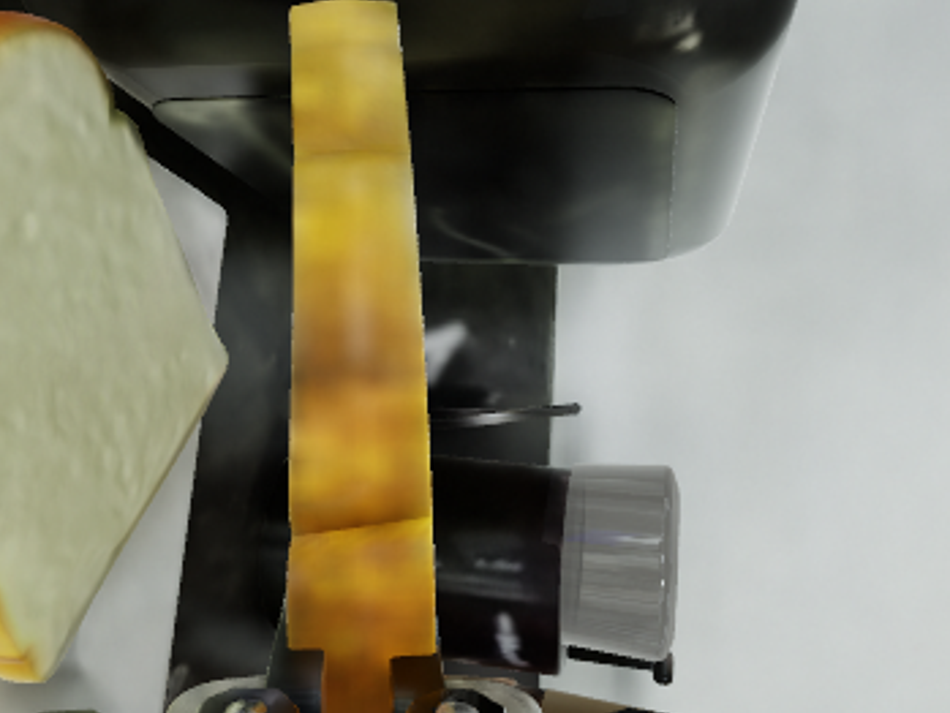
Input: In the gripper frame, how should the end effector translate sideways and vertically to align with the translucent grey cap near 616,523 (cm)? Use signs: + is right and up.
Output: [+9.4, -4.7]
